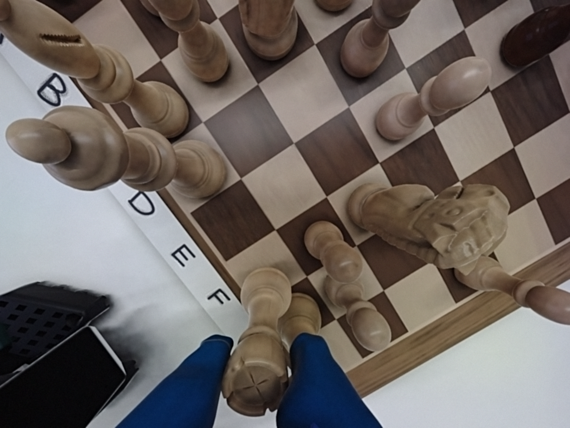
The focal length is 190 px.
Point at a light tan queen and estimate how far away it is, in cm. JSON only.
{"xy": [55, 139], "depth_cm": 3.8}
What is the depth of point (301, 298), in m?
0.13
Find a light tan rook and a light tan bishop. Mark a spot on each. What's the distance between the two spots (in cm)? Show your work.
Light tan rook: at (265, 384), depth ≈ 5.5 cm
Light tan bishop: at (91, 62), depth ≈ 6.1 cm
Gap in the image plane ≈ 11.3 cm
Depth gap = 6.1 − 5.5 = 0.6 cm
Straight-line distance = √(gap in the image plane² + depth gap²) = √(11.3² + 0.6²) = 11.3 cm
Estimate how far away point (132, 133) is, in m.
0.06
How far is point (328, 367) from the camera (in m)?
0.05
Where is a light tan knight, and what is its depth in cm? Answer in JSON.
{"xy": [480, 215], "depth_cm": 5.6}
